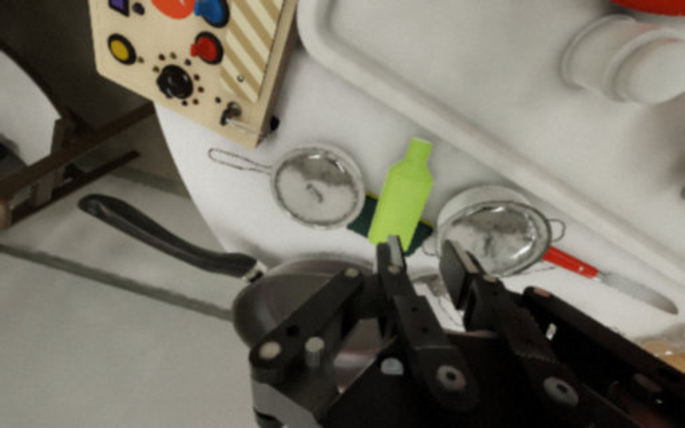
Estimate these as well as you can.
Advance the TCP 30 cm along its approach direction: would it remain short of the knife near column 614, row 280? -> Nope
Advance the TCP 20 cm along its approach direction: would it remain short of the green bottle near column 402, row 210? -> Nope
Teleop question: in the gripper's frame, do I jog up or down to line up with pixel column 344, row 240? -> Down
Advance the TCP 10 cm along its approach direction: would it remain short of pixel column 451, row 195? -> Yep
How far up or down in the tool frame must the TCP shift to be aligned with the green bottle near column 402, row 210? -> 1.2 cm down
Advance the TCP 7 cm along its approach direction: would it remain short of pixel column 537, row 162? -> Yep
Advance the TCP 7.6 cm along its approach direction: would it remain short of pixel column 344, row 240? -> Yep
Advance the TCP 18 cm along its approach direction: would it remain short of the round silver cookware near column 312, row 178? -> Nope
